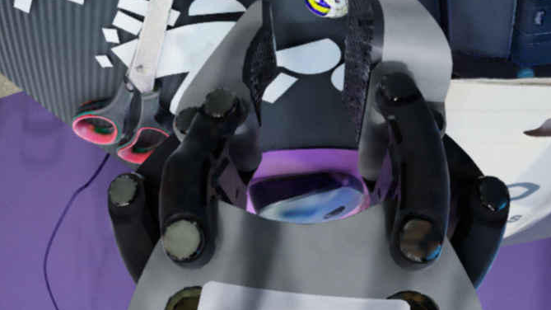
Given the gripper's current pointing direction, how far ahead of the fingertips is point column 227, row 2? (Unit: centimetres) 0.6 centimetres
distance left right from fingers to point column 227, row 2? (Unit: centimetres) Left 3.0 centimetres
